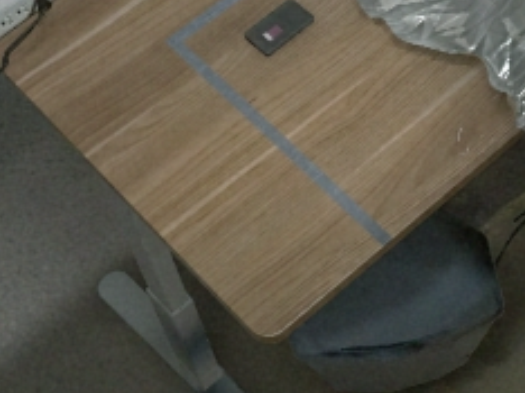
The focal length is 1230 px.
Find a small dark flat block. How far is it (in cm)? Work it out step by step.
Location: (277, 25)
Endpoints: (254, 46), (304, 7)
Apparent size = sqrt((304 - 254)^2 + (46 - 7)^2) = 63 px
Real size ≈ 10.0 cm
Distance = focal length * real size / apparent size = 1230 * 10.0 / 63 = 195.2 cm
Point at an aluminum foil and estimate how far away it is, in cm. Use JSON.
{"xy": [503, 32], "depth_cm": 178.8}
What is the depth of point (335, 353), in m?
2.203
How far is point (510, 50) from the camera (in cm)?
177.9
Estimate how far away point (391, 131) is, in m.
1.754
